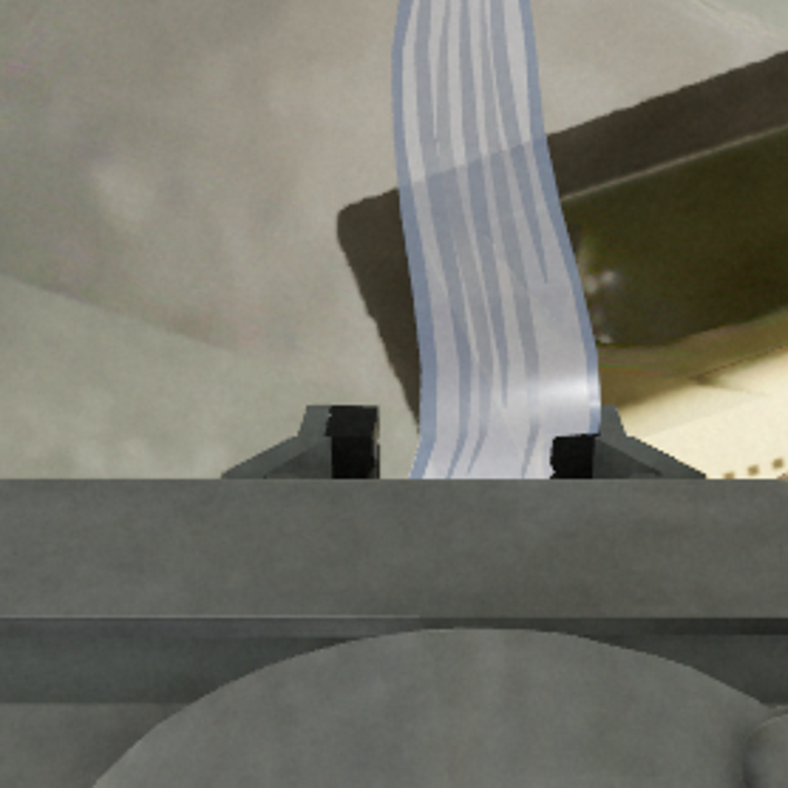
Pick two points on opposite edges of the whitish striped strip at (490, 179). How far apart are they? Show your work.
Actual size ≈ 2.9 cm
Edges: (397, 184), (555, 176)
Size in pixels = √((555 − 397)² + (184 − 176)²) = 158 px
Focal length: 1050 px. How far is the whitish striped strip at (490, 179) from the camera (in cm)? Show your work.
Distance from the camera = focal length × actual size ÷ size in pixels = 1050 × 2.9 ÷ 158 = 19.3 cm
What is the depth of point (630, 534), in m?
0.151
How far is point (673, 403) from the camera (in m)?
0.433
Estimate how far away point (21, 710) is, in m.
0.118
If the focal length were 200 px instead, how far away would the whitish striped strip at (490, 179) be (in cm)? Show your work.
Distance from the camera = focal length × actual size ÷ size in pixels = 200 × 2.9 ÷ 158 = 3.7 cm
